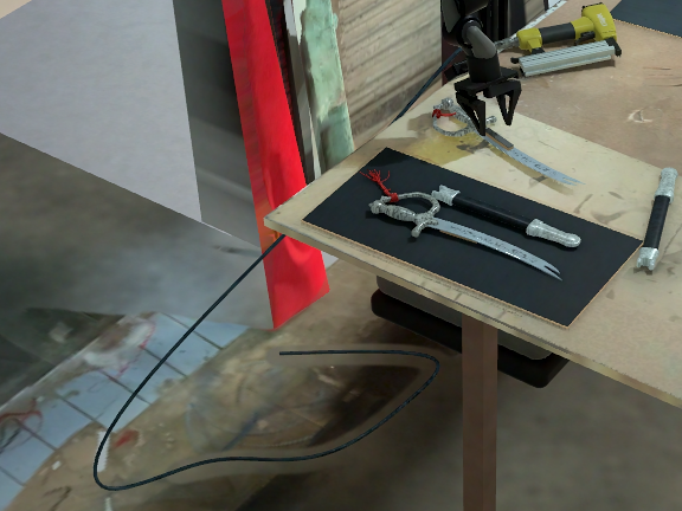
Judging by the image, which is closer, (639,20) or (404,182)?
(404,182)

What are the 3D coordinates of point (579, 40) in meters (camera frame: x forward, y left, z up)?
(3.153, -0.464, 0.418)

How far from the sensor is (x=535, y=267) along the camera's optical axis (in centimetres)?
264.9

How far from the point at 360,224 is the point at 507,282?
0.29 m

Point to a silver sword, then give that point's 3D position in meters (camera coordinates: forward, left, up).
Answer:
[532,162], at (2.863, -0.338, 0.164)

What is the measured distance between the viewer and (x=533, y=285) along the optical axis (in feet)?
8.58

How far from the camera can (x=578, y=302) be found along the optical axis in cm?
257.7

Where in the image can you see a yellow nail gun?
[591,27]

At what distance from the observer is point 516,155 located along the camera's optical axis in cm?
288.5

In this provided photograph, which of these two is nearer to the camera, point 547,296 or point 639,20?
point 547,296

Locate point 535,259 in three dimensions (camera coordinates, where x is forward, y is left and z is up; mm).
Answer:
(2656, -319, -7)

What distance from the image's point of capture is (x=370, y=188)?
2843mm

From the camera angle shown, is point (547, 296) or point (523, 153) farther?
point (523, 153)

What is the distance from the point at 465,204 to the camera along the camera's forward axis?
277.1 cm

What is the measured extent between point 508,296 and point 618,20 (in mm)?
888

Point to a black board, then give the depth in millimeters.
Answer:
(547, 265), 2644 millimeters

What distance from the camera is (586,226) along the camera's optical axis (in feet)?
8.95

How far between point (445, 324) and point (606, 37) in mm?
875

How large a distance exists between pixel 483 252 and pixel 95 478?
3.988 ft

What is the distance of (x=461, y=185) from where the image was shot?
283.7 centimetres
